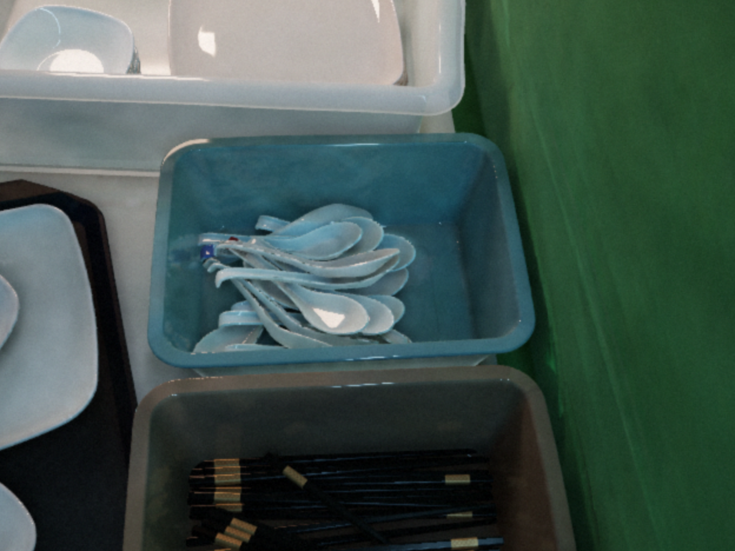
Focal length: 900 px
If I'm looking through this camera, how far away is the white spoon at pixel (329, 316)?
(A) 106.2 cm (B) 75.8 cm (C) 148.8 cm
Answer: (B)
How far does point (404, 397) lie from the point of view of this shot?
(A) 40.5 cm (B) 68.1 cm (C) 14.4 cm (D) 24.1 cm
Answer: (B)
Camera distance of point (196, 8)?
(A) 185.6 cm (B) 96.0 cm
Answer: (B)
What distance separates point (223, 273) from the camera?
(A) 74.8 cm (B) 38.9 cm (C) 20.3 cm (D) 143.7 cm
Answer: (A)
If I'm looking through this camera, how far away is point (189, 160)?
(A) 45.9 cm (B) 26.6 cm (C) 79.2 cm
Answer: (C)
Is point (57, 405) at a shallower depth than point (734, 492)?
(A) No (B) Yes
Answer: (A)
